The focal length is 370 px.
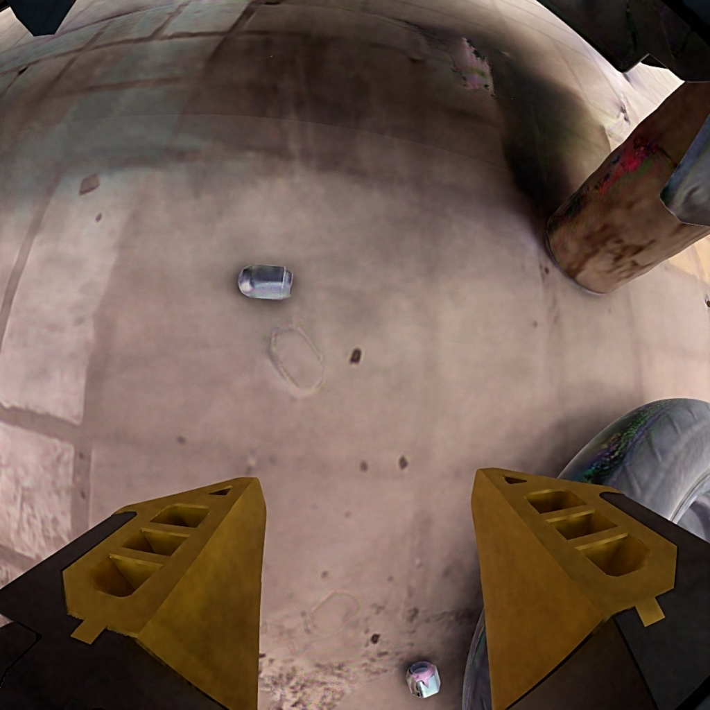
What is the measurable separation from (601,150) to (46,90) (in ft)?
2.115

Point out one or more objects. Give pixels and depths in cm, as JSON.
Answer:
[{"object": "chrome wheel nut", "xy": [252, 281], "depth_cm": 19.0}]

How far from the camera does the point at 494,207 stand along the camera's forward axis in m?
0.258

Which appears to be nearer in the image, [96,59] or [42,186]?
[42,186]

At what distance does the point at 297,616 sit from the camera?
0.553ft

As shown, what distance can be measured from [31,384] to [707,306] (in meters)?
0.671

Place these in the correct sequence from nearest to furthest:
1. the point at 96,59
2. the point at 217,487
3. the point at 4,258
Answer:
1. the point at 217,487
2. the point at 4,258
3. the point at 96,59

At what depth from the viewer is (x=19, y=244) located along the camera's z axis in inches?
7.24

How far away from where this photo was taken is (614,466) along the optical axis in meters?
0.153

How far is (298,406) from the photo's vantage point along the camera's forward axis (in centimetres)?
19.8

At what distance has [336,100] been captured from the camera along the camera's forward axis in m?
0.259

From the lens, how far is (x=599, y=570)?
3.7 centimetres

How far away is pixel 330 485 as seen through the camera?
0.191 m

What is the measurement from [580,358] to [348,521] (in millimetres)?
203

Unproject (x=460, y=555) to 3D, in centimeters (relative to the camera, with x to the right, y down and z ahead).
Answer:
(6.4, 12.2, 19.2)

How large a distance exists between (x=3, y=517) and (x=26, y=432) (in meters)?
0.066

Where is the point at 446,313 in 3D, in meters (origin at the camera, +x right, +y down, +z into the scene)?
(0.059, -0.027, 0.227)

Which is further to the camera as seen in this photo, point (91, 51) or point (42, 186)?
point (91, 51)
